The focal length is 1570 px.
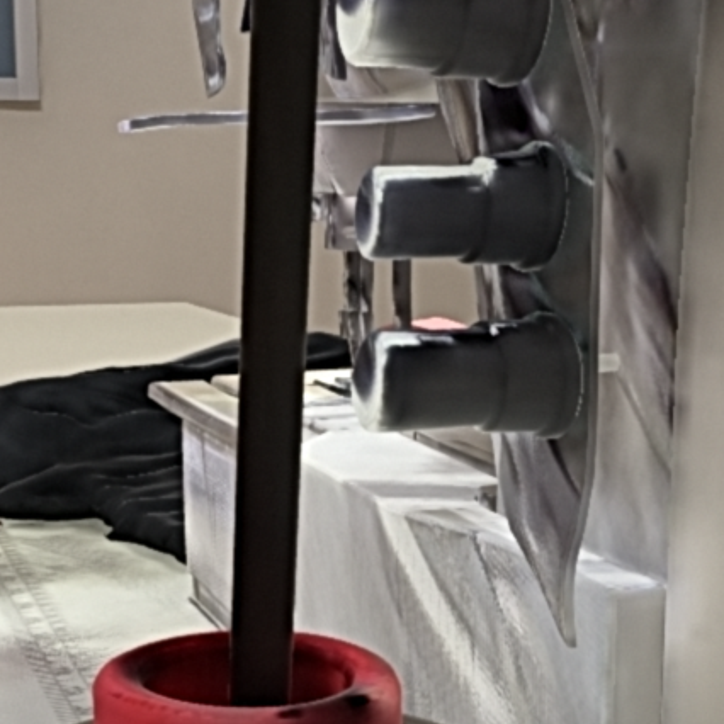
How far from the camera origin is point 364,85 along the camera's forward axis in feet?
1.725

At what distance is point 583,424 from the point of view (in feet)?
1.082

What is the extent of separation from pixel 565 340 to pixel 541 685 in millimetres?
102

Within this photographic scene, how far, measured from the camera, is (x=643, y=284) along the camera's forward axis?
1.189 feet

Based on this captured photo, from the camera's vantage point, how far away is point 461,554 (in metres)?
0.416

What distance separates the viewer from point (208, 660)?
0.159 m

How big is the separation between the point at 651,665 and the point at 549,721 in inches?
1.40

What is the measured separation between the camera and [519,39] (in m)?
0.335

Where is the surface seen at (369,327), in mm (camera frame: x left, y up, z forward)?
(-3, 13, 620)

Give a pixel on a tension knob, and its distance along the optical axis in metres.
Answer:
[490, 383], 0.319 metres

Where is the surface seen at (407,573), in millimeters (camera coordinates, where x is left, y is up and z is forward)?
(-13, -59, 438)

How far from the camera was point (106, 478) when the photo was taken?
2.858 ft

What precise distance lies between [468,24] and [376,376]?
74mm

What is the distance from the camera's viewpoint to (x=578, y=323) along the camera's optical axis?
332 mm

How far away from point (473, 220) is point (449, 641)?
0.145m
